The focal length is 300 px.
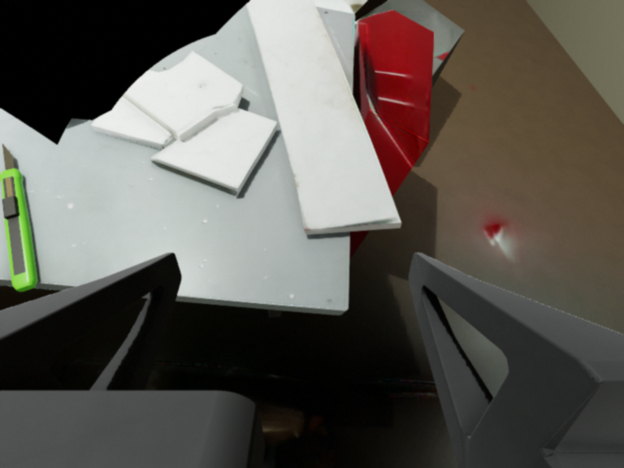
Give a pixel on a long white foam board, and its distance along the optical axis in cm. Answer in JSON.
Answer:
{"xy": [335, 127], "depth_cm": 36.0}

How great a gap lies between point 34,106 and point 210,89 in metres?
0.393

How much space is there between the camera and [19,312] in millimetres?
68

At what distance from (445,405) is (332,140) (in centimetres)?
30.3

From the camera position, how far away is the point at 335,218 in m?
0.302

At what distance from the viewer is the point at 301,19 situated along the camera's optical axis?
1.491 feet

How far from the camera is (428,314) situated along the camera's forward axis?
110 mm

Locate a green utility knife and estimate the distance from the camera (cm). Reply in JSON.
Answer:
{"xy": [15, 191], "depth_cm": 27.6}

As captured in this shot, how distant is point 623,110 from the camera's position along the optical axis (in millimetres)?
1326

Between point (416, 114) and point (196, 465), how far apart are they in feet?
1.631

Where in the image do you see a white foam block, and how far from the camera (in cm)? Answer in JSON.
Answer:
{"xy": [214, 90], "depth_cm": 35.2}

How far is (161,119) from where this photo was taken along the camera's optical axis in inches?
12.70

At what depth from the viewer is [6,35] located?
13 millimetres

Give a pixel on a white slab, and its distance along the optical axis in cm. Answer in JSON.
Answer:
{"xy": [247, 139], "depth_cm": 33.7}

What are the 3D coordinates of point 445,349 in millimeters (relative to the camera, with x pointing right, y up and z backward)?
(46, -40, -102)

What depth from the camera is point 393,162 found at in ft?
1.628

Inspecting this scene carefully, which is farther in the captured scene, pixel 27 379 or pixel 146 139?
pixel 146 139

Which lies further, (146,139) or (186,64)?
(186,64)

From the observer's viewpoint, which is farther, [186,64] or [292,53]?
[292,53]

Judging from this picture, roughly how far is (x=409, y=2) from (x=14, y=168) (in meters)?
1.213

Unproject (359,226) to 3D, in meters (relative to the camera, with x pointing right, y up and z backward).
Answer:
(0.049, 0.008, -0.304)
